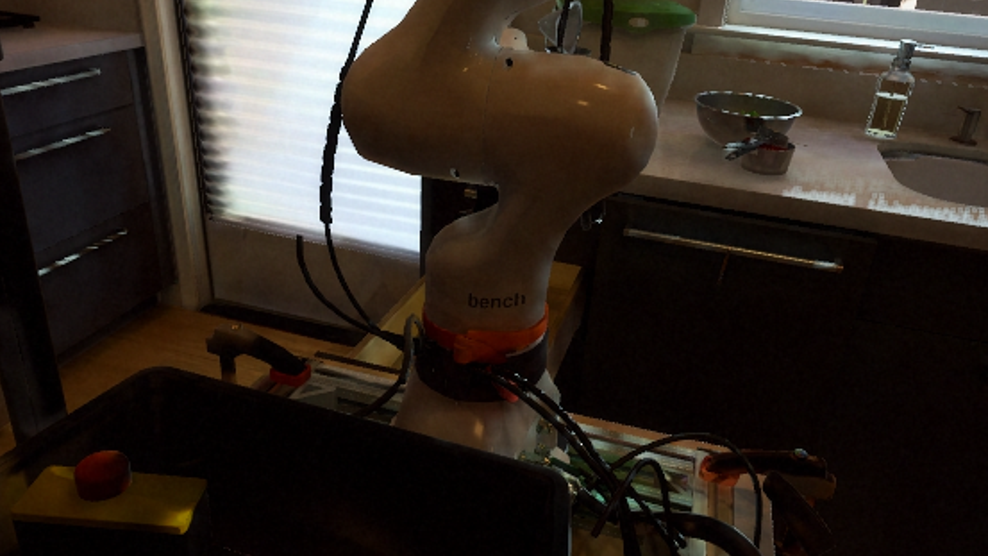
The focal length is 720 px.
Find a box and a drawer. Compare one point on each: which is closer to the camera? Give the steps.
Box: at (127, 539), depth ≈ 43.8 cm
Drawer: at (36, 106), depth ≈ 180.4 cm
Depths: 43.8 < 180.4
Answer: box
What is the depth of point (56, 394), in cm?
52.7
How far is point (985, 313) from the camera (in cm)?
112.6
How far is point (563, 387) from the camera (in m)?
1.41
